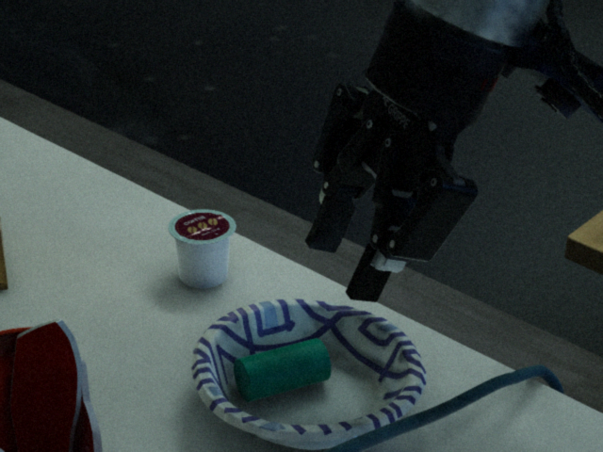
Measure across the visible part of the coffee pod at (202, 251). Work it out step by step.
True span ≈ 6.2 cm
Endpoints: (202, 209), (202, 287)
Apparent span = 287 - 209 = 78 px
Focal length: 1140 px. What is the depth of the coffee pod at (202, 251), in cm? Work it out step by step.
Distance from the camera = focal length × true span / apparent span = 1140 × 6.2 / 78 = 90.6 cm
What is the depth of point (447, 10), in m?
0.63
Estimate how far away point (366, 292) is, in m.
0.70
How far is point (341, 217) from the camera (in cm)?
74.4
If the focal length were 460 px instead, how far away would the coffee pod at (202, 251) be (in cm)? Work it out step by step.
Distance from the camera = focal length × true span / apparent span = 460 × 6.2 / 78 = 36.6 cm
